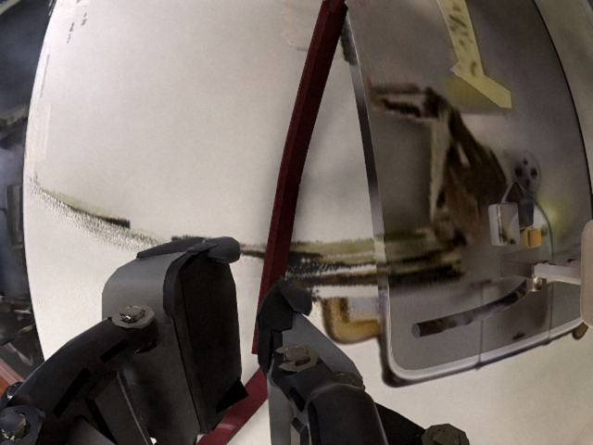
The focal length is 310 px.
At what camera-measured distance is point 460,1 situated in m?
0.16

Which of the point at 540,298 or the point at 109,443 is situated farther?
the point at 540,298

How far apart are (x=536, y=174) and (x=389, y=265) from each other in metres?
0.12

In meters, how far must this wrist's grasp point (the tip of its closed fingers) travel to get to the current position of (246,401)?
0.08

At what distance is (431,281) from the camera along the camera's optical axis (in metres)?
0.16

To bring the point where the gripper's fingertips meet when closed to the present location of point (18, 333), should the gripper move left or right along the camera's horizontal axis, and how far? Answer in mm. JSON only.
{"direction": "left", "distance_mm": 742}

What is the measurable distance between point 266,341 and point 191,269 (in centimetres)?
2.9

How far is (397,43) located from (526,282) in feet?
0.51

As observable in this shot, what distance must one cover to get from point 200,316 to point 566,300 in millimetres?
231

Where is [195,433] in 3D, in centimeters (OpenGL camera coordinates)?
(-2.7, -5.7, -6.7)

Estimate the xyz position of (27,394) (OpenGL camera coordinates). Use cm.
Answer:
(-3.7, -2.4, -2.6)

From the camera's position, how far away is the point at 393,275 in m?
0.16

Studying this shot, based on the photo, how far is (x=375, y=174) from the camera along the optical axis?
0.16 m

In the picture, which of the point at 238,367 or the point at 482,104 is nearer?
the point at 238,367

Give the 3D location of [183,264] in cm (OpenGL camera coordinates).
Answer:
(-2.6, -1.0, -6.8)

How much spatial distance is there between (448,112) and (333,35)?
0.288 ft

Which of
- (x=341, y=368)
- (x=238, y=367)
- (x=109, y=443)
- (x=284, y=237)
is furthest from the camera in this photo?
(x=284, y=237)

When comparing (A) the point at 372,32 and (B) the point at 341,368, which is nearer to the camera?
(B) the point at 341,368

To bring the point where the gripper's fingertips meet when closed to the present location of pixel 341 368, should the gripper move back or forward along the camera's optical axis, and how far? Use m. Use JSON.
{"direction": "back", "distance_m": 0.045}

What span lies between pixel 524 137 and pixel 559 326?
13.4 cm

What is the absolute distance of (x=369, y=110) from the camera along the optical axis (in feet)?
0.52

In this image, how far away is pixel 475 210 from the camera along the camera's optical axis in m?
0.16

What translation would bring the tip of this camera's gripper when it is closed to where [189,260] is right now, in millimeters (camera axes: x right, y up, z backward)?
(-11, 20, 38)

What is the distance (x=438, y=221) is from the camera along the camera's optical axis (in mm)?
157

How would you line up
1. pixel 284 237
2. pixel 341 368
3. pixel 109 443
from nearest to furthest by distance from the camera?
pixel 109 443
pixel 341 368
pixel 284 237

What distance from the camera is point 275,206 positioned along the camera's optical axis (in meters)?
0.15

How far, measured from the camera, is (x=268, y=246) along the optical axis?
146 millimetres
